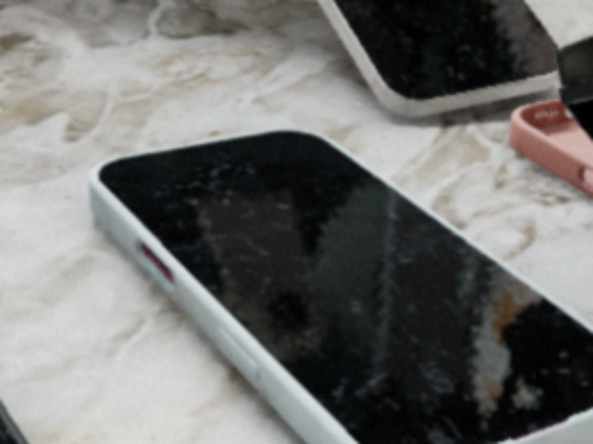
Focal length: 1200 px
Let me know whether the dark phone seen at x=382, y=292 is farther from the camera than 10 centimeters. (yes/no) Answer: Yes.
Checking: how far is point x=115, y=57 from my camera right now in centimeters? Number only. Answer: 42
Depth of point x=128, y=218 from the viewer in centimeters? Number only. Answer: 30
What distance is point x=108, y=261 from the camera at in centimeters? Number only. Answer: 30
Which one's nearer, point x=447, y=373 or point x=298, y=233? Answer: point x=447, y=373
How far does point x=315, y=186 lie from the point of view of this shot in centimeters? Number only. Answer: 32
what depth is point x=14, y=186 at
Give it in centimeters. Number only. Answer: 33
